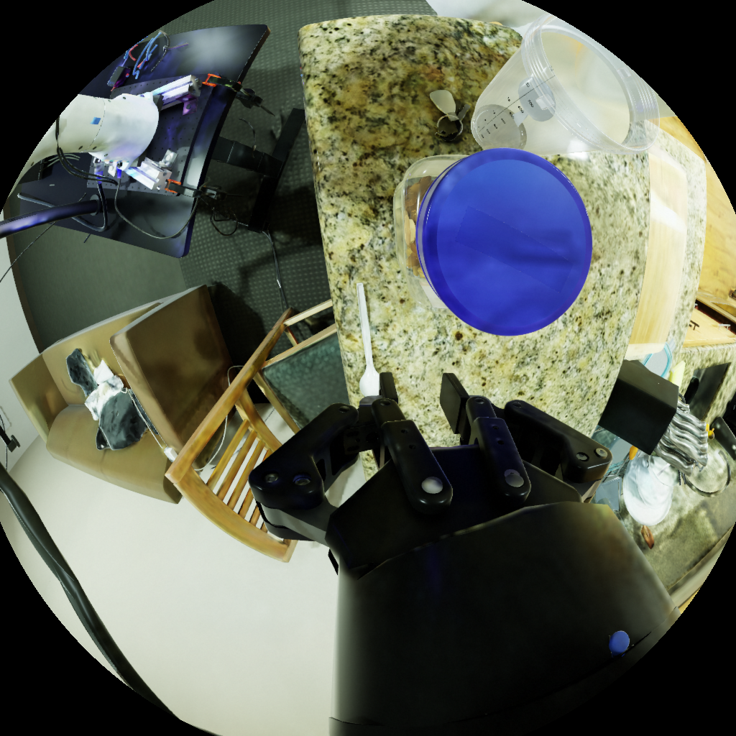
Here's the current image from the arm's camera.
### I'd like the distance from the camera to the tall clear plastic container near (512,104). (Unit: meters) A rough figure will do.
roughly 0.11 meters

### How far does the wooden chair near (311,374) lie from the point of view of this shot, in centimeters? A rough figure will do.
roughly 78 centimeters

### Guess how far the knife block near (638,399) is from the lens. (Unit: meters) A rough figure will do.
roughly 0.35 meters

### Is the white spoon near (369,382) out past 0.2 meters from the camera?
yes

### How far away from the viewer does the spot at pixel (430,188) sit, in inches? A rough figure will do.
roughly 5 inches

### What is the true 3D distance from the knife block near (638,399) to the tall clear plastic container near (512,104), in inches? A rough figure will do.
roughly 22 inches

